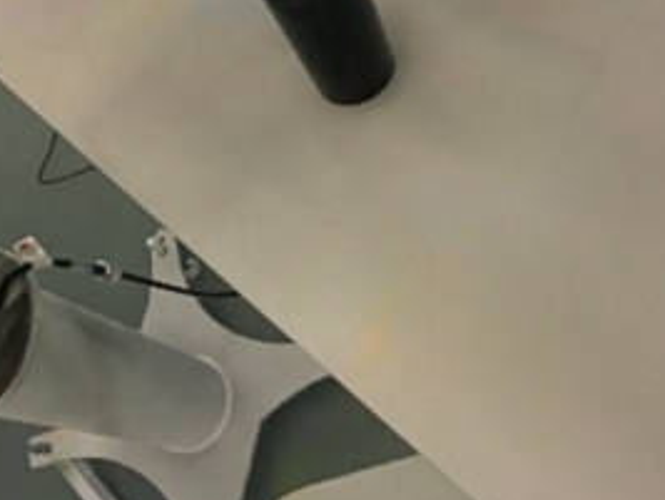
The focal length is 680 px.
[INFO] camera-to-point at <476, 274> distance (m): 0.646
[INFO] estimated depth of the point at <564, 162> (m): 0.657
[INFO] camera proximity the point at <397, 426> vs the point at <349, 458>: point at <397, 426>
